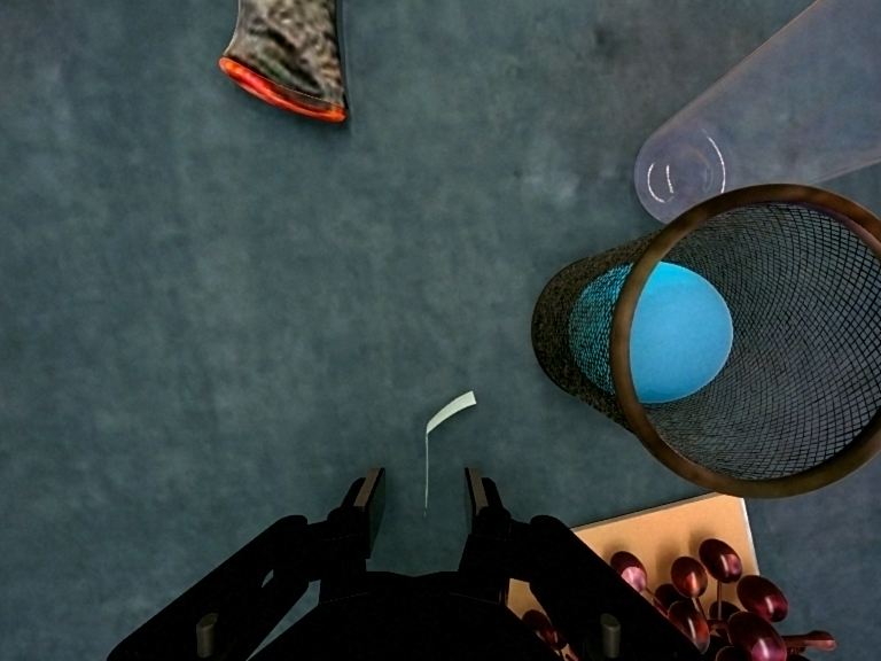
> need to line up on the small pale strip @ (466, 397), how much each way
In metres, please. Reply in plain English.
The sideways and vertical offset from the gripper's axis to the small pale strip @ (466, 397) is 0.022 m right and 0.042 m up.
> Pixel (703, 606): offset from the fingertips, in the hand frame (metres)? Reply in plain English.
Reaching pixel (703, 606) means the fingers travel 0.152 m right, 0.073 m down and 0.015 m forward.
> How far must you still advance to be level with the small pale strip @ (466, 397) (metres)? Reply in plain English.
Counting only the direction the gripper points, the small pale strip @ (466, 397) is ahead of the jaw tips by 0.019 m.
> how far pixel (334, 88) from gripper fingers
In metres, please. Reply in plain English.
Pixel (334, 88) sits 0.200 m from the gripper's fingertips.
> What's the camera depth reading for pixel (683, 550) (metres)? Reply in plain English.
The camera sees pixel (683, 550) at a depth of 0.188 m.
> Lateral offset direction of pixel (683, 550) relative to the TCP: left or right? Reply in plain English.
Aligning the TCP with pixel (683, 550) requires a shift to the right.
